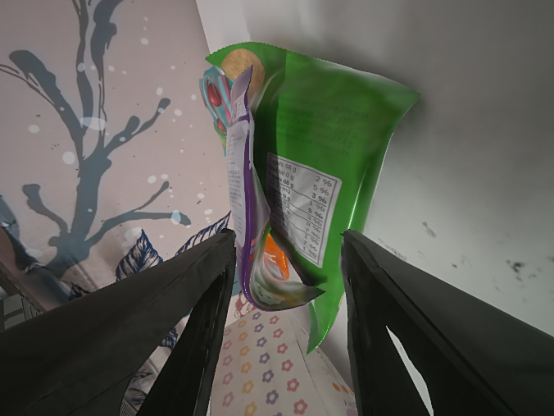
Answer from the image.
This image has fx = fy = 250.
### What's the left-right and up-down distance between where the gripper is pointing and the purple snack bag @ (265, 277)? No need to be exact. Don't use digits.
Two centimetres left, seven centimetres down

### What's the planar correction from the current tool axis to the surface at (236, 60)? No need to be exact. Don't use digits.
Four centimetres left, six centimetres up

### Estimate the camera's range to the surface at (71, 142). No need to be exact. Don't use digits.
Thirty-seven centimetres

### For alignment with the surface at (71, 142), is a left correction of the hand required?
Yes

